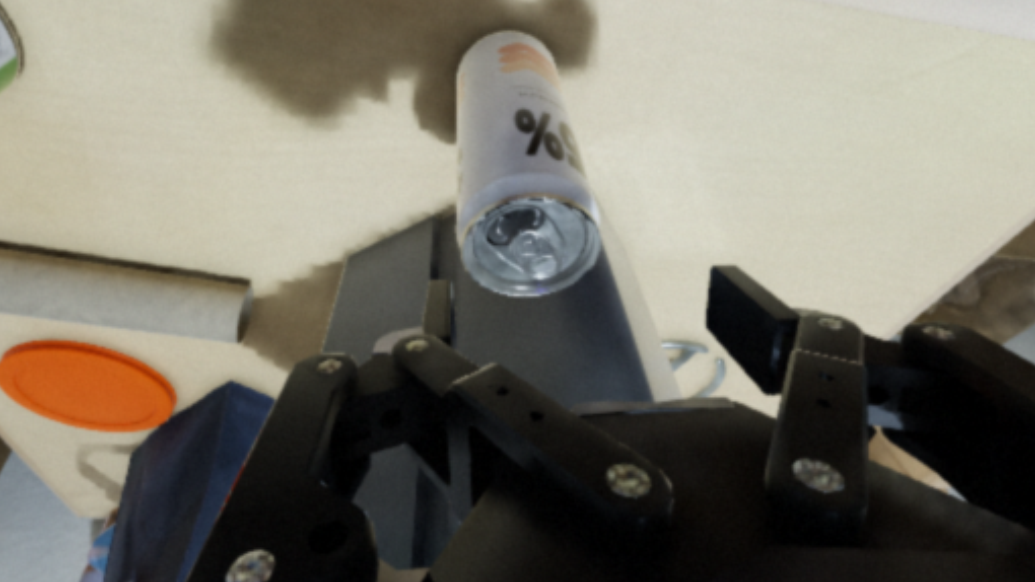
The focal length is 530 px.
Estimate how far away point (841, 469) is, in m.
0.07
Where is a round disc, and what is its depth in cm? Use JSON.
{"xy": [124, 406], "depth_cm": 54.5}
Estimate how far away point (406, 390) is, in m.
0.11
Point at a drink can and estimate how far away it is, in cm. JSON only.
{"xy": [508, 248], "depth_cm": 20.8}
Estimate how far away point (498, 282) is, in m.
0.22
